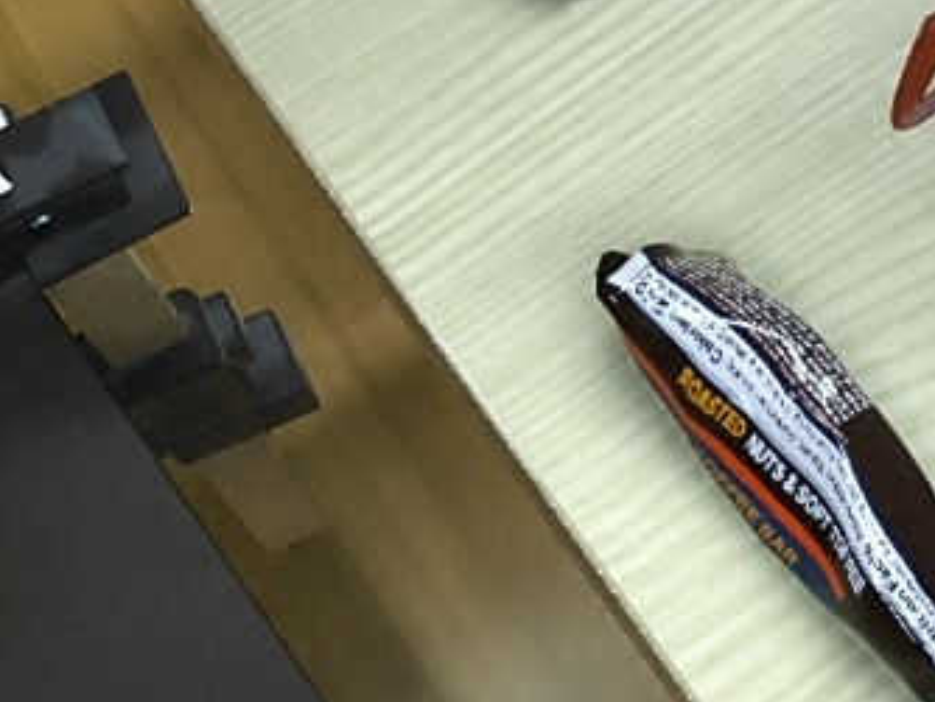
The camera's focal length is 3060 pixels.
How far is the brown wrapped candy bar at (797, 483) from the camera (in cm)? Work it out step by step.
Actual size ≈ 3.9 cm
Opposite edges: (747, 523), (884, 417)
Size in the image = √((884 - 747)² + (523 - 417)²) = 173 px
Distance from the camera = focal length × actual size / size in the image = 3060 × 3.9 / 173 = 69.0 cm
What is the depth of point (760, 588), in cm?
65.5
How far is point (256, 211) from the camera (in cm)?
144.5
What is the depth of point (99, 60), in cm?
146.8
